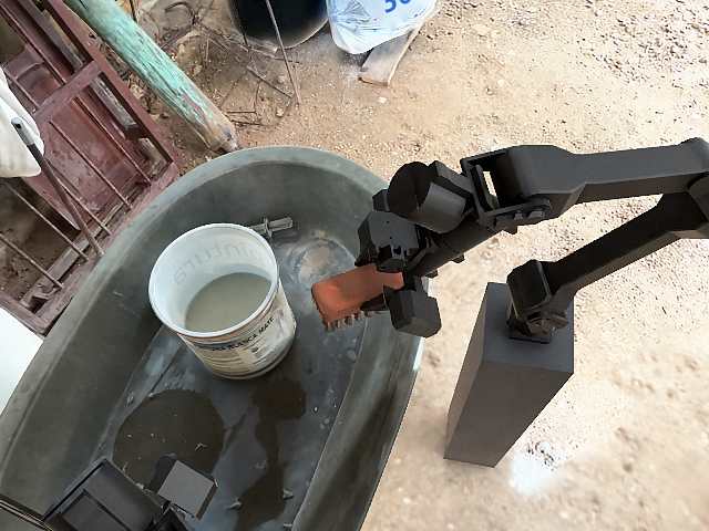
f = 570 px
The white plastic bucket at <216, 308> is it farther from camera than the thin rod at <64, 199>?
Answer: nope
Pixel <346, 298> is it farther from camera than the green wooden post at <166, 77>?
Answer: nope
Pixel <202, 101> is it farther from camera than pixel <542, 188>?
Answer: yep
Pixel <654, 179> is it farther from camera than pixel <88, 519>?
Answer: yep
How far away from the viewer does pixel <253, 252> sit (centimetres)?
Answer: 86
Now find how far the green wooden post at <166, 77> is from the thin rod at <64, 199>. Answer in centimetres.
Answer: 68
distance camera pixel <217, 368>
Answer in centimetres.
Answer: 87
